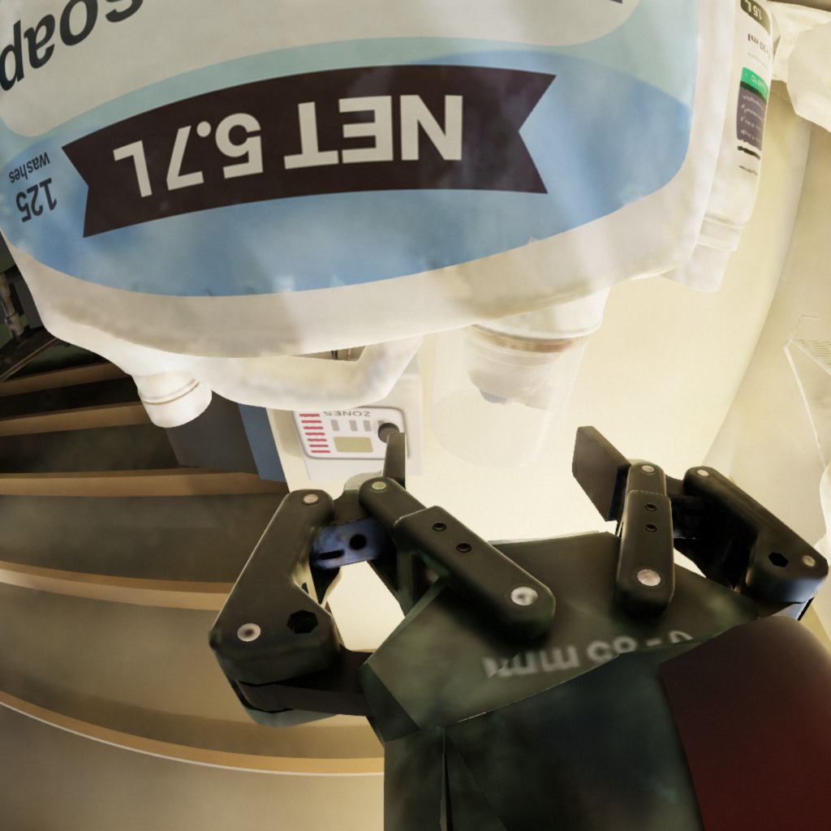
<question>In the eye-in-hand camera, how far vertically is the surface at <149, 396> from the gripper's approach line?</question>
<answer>1.8 cm up</answer>
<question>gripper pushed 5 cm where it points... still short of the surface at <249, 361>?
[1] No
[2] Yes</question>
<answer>[1] No</answer>
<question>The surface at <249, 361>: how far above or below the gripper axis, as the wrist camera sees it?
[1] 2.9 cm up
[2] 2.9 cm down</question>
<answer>[1] 2.9 cm up</answer>
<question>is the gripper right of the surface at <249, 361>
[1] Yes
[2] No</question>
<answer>[1] Yes</answer>
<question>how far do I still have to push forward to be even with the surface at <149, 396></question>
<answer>1.4 cm</answer>
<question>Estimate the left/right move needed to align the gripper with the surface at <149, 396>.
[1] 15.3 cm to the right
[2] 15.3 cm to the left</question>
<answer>[2] 15.3 cm to the left</answer>
